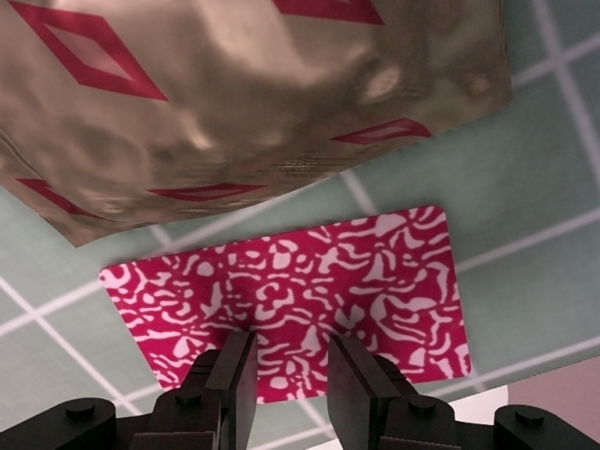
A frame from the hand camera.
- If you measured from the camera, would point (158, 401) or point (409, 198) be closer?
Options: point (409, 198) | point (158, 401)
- point (158, 401)
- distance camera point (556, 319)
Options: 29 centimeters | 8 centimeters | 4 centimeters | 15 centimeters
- 15 centimeters
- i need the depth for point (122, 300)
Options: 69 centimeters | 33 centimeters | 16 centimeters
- 16 centimeters
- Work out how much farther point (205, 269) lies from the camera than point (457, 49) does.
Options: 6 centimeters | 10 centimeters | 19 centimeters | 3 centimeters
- 6 centimeters
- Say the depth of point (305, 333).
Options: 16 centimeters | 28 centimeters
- 16 centimeters
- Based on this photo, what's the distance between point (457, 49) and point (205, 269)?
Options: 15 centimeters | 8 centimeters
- 8 centimeters
